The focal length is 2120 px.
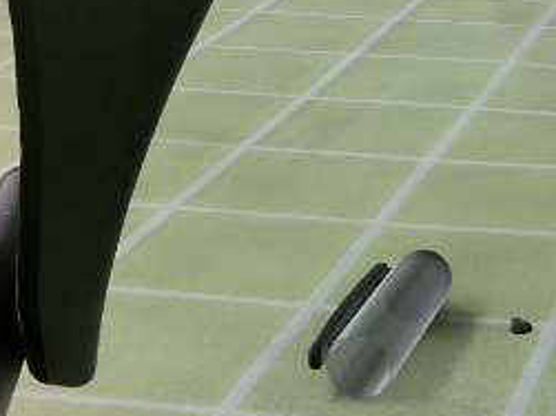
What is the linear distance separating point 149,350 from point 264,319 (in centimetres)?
2.2

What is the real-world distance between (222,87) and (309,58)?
0.122ft

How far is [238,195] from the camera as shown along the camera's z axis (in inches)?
15.81

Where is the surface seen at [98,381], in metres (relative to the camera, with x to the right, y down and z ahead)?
(-0.026, 0.025, 0.308)

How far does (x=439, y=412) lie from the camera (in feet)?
0.967

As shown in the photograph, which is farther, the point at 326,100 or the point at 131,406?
the point at 326,100

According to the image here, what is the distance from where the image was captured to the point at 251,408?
297 millimetres

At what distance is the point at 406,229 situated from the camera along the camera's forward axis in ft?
1.246

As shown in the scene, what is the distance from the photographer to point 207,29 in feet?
1.817

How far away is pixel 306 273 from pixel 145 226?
0.040 meters

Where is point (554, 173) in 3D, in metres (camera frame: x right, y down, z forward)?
(0.054, -0.007, 0.415)

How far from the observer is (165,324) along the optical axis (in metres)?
0.331

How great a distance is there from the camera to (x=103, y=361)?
316 millimetres

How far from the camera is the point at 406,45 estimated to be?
535mm

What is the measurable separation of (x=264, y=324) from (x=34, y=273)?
151 mm

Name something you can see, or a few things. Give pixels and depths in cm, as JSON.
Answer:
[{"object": "clear pen cap", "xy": [384, 315], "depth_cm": 30.5}]
